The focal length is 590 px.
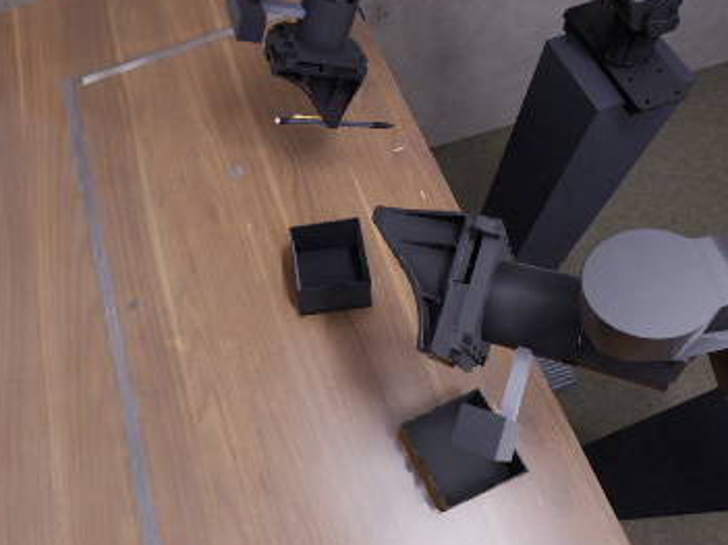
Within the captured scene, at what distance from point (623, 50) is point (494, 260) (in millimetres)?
595

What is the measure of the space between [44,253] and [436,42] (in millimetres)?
1077

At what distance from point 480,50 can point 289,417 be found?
1194 mm

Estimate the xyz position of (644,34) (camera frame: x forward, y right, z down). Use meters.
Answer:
(0.811, 0.340, -0.302)

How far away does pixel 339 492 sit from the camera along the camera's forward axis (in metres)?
0.655

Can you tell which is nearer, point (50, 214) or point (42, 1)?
point (50, 214)

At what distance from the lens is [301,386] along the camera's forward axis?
699mm

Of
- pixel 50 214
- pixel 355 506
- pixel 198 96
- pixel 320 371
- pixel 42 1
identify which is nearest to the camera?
pixel 355 506

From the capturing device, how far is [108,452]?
65.9 cm

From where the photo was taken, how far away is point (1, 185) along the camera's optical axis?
2.631ft

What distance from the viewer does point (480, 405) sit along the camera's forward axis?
2.167 ft

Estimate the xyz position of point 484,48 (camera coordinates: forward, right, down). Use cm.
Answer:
(155.3, 28.7, -56.9)

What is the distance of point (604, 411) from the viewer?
158.1cm

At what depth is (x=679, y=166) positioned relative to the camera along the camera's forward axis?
1.866m

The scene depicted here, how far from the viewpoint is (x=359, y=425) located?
68.4 cm

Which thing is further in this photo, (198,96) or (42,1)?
(42,1)

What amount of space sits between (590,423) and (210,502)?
1.156 meters
